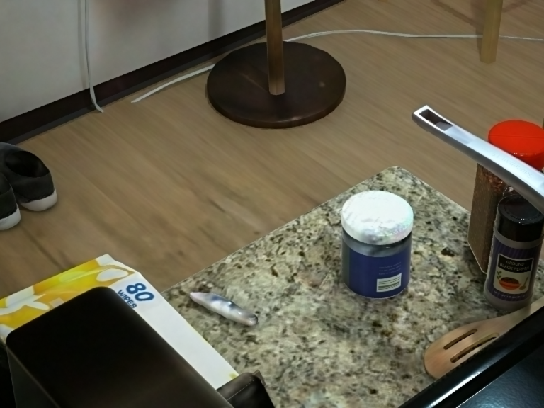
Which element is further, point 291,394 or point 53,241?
point 53,241

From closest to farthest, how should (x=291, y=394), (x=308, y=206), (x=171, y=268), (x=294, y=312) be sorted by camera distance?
(x=291, y=394) < (x=294, y=312) < (x=171, y=268) < (x=308, y=206)

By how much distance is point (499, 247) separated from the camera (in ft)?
3.30

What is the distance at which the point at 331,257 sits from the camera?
3.636 ft

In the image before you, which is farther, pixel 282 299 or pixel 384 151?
pixel 384 151

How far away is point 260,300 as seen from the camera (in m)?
1.06

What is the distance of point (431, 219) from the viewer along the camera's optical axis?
1.15 m

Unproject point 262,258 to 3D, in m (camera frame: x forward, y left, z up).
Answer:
(1.109, 0.010, -0.054)

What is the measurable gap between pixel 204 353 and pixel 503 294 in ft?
0.95

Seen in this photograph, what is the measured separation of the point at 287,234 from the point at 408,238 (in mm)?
152

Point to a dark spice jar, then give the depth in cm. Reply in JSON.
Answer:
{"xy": [520, 267], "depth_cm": 100.9}

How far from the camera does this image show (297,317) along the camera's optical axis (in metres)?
1.04

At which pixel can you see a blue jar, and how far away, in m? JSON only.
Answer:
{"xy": [361, 271], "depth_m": 1.042}

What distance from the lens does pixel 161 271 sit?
237.4cm

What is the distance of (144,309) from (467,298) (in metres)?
0.31

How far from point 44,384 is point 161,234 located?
1.94 meters

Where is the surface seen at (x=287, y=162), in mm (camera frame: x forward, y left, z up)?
(2665, -38, 99)

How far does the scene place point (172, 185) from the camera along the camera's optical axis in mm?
2601

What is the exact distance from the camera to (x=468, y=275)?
42.72 inches
